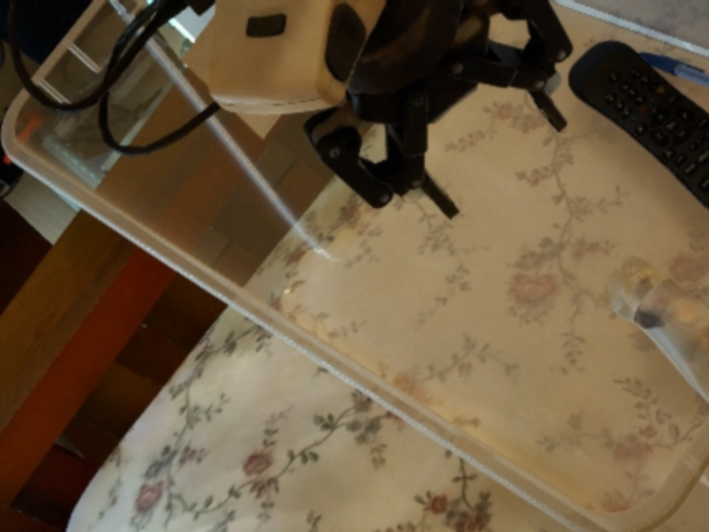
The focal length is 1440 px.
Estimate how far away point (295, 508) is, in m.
1.02
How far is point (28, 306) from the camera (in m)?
1.13
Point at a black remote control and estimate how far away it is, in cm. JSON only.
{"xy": [640, 101], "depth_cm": 100.8}
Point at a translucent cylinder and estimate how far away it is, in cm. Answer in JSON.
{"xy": [703, 352], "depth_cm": 89.3}
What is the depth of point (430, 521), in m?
0.96
